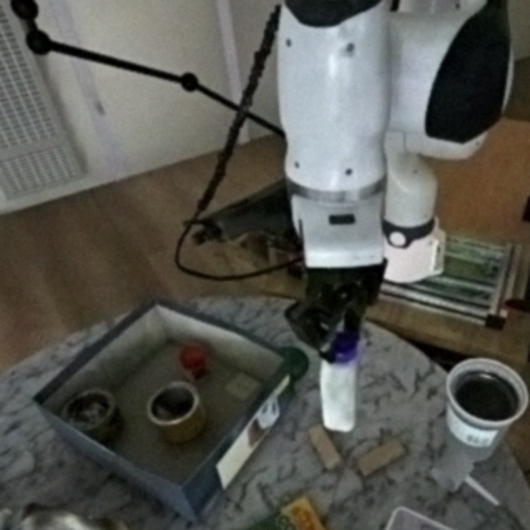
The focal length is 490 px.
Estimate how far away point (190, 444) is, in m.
0.82
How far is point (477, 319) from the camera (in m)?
1.04
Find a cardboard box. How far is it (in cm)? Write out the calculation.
Location: (153, 464)
Endpoints: (92, 343), (257, 447)
Size in the image = sqrt((257 - 92)**2 + (447 - 343)**2) = 195 px
Physical size ~ 33.7 cm
Distance = focal length * physical size / size in the image = 490 * 33.7 / 195 = 84.7 cm
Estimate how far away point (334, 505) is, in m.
0.74
